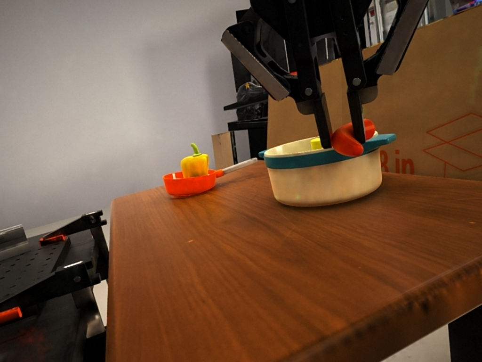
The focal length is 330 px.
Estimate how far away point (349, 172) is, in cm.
30.7
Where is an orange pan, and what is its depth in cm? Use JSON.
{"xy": [180, 184], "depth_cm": 50.0}
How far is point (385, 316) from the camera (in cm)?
15.3
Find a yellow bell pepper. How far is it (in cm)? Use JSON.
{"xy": [189, 168], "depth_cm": 50.6}
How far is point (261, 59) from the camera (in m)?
0.220
